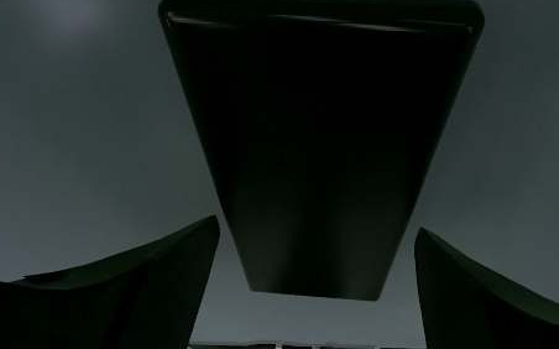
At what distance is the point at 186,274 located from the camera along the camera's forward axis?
0.399 ft

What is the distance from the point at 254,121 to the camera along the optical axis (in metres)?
0.11

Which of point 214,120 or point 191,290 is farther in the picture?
point 191,290

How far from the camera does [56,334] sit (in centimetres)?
6.7

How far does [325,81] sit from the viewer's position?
0.302 ft

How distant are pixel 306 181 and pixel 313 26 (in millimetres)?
53

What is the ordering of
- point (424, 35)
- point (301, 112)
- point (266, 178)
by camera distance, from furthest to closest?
point (266, 178)
point (301, 112)
point (424, 35)

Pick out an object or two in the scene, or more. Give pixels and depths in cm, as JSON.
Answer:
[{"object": "black rectangular slab", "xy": [315, 160], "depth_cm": 11.4}]

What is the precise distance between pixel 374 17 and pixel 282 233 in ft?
0.30

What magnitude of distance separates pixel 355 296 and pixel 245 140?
0.390ft

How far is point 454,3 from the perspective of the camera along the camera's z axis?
79 millimetres

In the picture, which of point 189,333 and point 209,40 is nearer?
point 209,40

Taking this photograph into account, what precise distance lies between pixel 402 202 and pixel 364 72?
54 millimetres

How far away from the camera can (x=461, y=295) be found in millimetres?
94

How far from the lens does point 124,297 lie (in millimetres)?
88

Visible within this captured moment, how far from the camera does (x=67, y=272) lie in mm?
85

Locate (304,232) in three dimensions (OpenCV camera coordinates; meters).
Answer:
(0.011, 0.023, 0.146)

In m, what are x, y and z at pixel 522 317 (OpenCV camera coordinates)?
(0.049, 0.029, 0.068)
